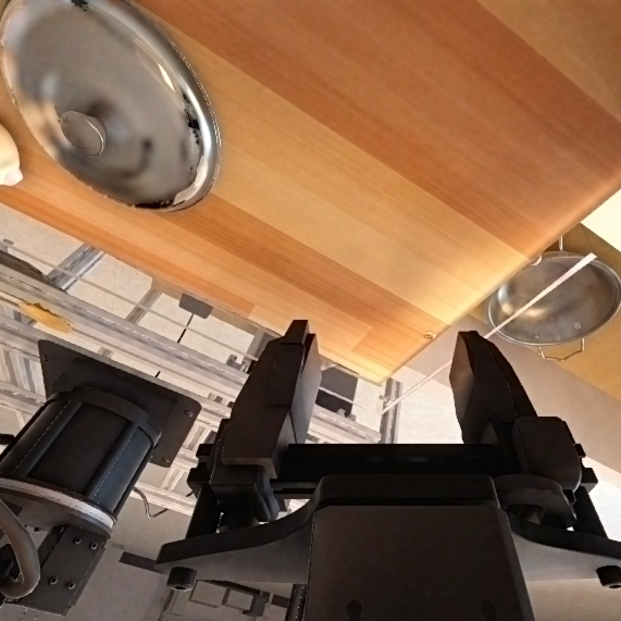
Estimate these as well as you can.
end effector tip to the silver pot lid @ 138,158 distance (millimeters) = 132
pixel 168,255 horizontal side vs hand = left
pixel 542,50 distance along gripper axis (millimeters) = 60
